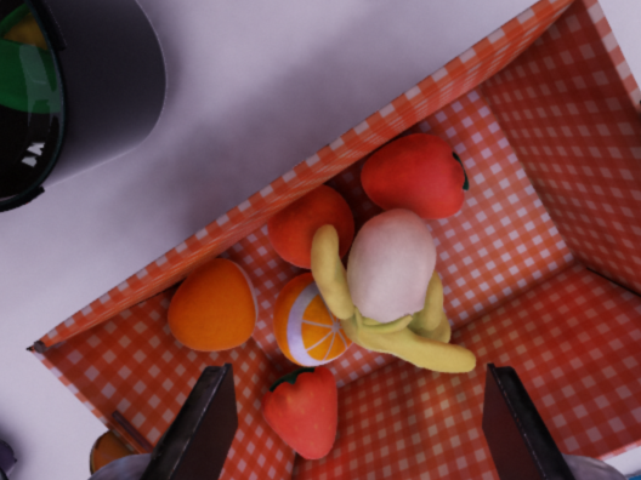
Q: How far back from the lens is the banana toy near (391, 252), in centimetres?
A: 17.3 cm
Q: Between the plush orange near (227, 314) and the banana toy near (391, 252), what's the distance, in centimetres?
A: 10.0 cm
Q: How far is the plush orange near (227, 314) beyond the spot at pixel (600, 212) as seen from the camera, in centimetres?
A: 4.6 cm
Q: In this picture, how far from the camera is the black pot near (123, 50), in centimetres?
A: 18.2 cm
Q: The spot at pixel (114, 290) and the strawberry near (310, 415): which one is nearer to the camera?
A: The spot at pixel (114, 290)
